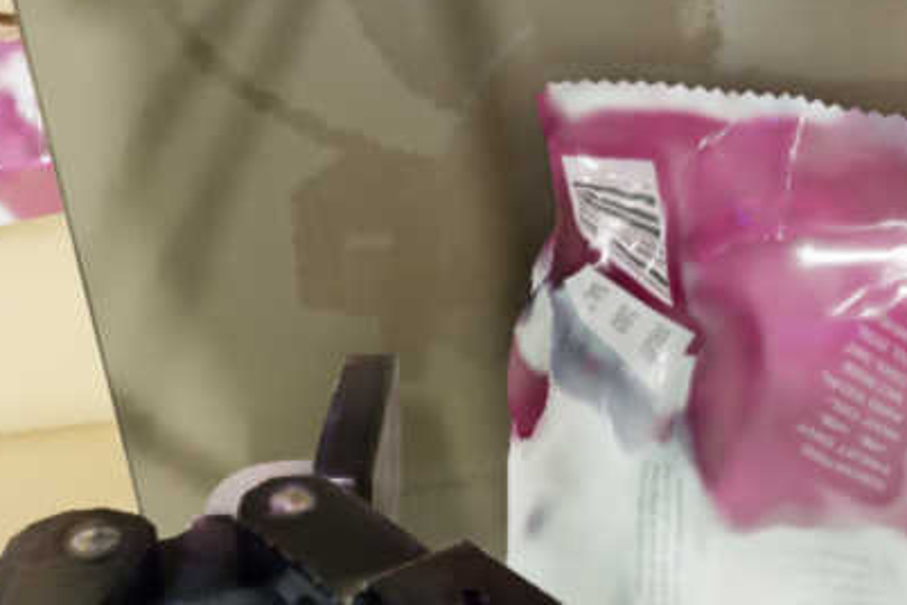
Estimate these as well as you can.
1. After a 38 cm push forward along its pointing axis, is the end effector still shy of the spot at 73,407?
No.
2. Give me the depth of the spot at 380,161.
16.7 cm.
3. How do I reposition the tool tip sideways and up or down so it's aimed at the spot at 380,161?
Left 4.6 cm; up 3.2 cm.
